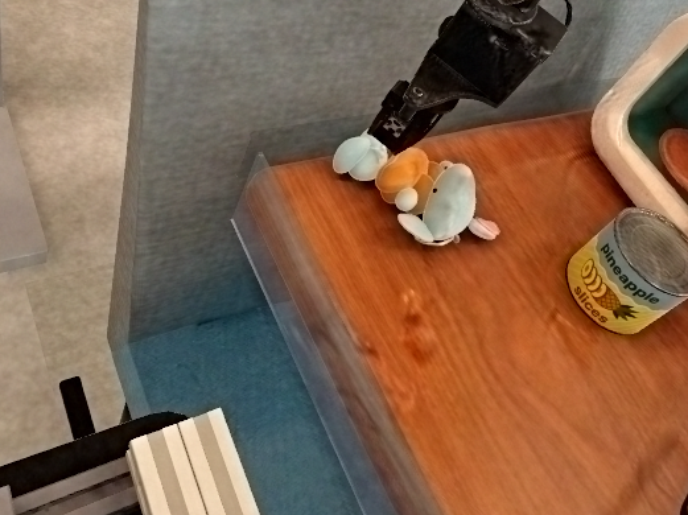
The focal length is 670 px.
the tin can located at [613, 268] width (real) = 3.3 inches
the tin can located at [613, 268] observed depth = 16.2 inches
